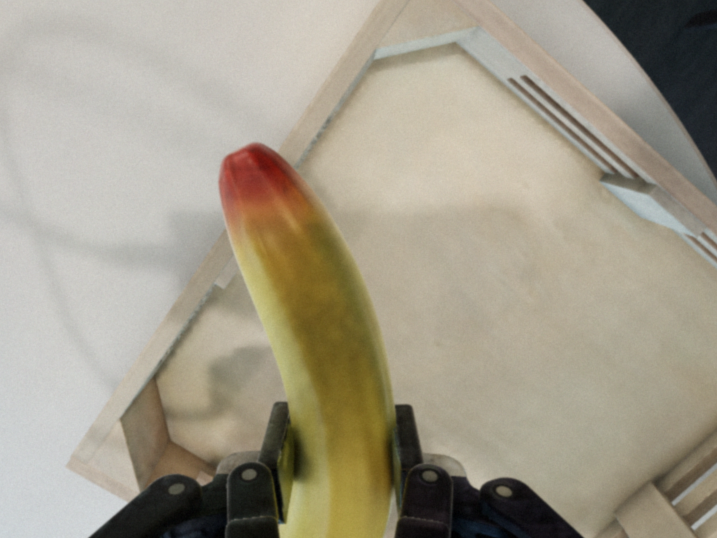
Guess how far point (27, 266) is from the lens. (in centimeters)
I'd say 29 cm.

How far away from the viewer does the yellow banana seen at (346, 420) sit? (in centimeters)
16 cm or so.

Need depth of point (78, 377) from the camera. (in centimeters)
It's roughly 31 cm from the lens.

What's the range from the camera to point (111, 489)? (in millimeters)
Estimated at 269 mm.

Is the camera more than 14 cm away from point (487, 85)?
yep

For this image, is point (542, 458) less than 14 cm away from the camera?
nope

